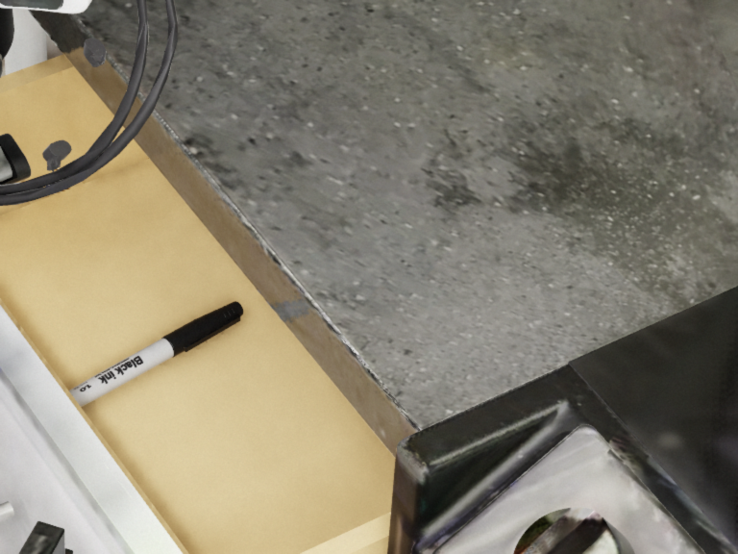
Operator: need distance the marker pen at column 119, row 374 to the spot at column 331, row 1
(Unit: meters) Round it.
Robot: about 0.2 m
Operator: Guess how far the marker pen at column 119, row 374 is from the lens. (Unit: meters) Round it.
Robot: about 1.5 m
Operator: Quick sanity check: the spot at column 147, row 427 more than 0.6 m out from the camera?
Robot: yes
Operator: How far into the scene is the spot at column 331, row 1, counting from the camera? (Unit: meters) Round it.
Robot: about 1.5 m
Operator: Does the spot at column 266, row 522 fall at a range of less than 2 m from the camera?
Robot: yes
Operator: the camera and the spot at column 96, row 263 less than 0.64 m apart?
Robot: no
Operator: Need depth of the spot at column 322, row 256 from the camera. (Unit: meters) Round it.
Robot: about 1.4 m
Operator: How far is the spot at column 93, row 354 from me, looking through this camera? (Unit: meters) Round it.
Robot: about 1.5 m
